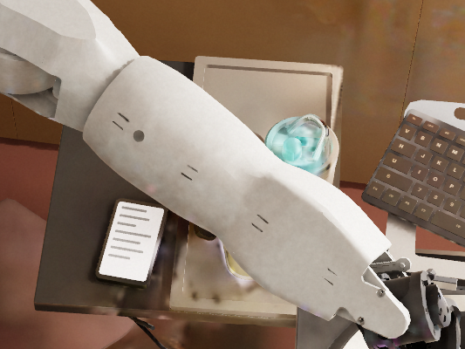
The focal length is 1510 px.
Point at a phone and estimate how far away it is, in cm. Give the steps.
Pixel: (136, 218)
Endpoints: (105, 236), (158, 250)
Size in the image = sqrt((158 - 105)^2 + (250 - 236)^2) = 55 px
True size ≈ 7.5 cm
Distance from the camera = focal length * true size / size in the image = 1510 * 7.5 / 55 = 205.9 cm
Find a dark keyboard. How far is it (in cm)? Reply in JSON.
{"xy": [446, 158], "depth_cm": 159.5}
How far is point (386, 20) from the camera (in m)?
2.425
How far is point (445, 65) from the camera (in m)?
2.495
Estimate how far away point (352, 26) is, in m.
2.448
